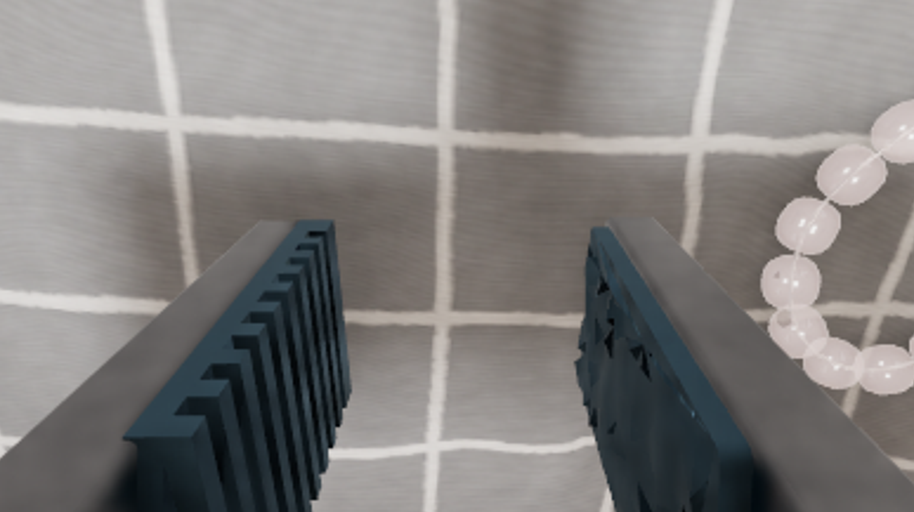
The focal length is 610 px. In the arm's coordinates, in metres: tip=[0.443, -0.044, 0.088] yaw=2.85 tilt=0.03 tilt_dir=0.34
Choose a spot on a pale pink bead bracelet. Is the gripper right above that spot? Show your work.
Pale pink bead bracelet: at (901, 130)
Going straight down, the gripper lands at: (468, 202)
Gap right in the image: about 0.077 m
Gap up in the image: about 0.014 m
Image right, in the arm's axes = (cos(yaw), sin(yaw)) = (cos(2.85), sin(2.85)) = (-0.958, 0.287)
Image up, in the arm's axes = (-sin(yaw), cos(yaw)) = (-0.287, -0.958)
Move = gap right * image right + gap up * image up = 0.077 * (-0.958, 0.287) + 0.014 * (-0.287, -0.958) = (-0.078, 0.009) m
Target = tip + move = (0.443, -0.044) + (-0.078, 0.009) = (0.365, -0.035) m
Length of the move = sqrt((-0.078)^2 + 0.009^2) = 0.079 m
Lined up (within 0.02 m)? 0.079 >= 0.02, so no
